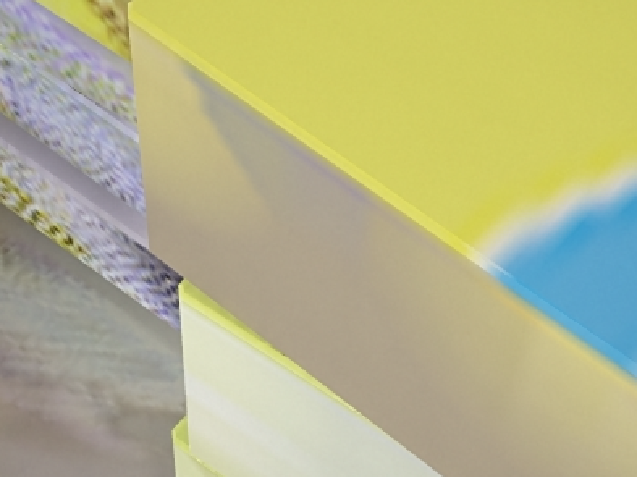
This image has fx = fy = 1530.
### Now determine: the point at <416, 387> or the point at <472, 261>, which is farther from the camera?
The point at <416, 387>

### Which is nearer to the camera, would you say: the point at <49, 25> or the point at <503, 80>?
The point at <503, 80>

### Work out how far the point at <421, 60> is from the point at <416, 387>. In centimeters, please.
4.8 centimetres

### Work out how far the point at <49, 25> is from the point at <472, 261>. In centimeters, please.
14.5 centimetres

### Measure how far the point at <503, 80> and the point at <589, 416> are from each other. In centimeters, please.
4.6 centimetres

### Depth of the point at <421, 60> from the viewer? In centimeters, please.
20.6 centimetres

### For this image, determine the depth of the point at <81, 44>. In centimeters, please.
30.3 centimetres

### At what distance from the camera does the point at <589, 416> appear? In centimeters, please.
19.4 centimetres

